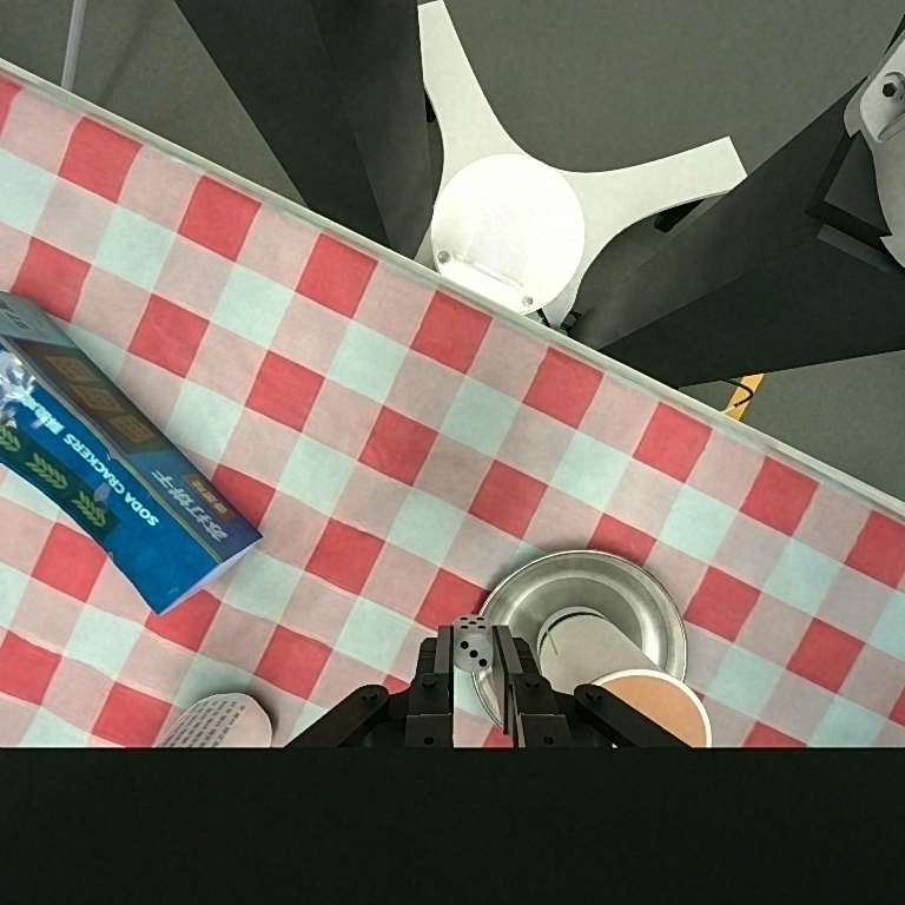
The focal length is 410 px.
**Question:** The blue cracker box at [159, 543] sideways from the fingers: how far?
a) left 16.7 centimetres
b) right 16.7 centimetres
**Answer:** a) left 16.7 centimetres

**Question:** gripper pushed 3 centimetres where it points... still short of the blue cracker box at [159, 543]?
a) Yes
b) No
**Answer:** a) Yes

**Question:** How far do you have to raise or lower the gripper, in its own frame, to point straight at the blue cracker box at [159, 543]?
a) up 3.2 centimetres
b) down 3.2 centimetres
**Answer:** a) up 3.2 centimetres

